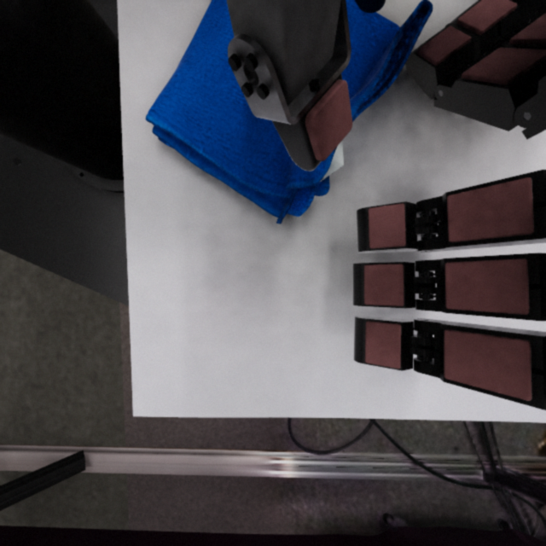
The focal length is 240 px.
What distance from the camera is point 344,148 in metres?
0.19

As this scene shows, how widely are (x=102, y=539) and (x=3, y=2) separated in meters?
1.39

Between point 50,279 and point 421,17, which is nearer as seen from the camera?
point 421,17

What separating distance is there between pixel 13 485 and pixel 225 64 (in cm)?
119.9

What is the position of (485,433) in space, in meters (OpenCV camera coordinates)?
(0.712, 0.538, 0.816)

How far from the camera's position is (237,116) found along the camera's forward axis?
0.528ft

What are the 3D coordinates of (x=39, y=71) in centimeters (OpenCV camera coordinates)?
(-18.8, -16.2, 19.6)

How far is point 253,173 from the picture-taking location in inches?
6.59

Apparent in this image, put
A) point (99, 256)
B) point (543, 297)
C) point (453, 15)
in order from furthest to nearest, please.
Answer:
point (99, 256) → point (453, 15) → point (543, 297)

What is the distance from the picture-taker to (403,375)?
7.87 inches

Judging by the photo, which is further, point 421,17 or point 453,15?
point 453,15

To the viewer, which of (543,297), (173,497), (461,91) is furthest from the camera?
(173,497)

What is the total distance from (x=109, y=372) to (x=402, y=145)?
1040 mm

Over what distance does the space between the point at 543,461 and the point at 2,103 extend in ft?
5.00

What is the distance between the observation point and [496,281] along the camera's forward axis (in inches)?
4.28

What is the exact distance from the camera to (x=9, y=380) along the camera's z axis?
0.86 m

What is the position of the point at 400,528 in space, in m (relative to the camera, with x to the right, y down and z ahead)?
(0.434, 0.870, 0.830)

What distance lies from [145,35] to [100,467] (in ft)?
3.87

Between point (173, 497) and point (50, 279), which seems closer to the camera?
point (50, 279)

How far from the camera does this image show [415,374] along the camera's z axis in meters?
0.20

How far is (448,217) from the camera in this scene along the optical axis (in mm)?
121

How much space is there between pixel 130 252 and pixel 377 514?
1221 millimetres

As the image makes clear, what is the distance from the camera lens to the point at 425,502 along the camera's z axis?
87.1 centimetres
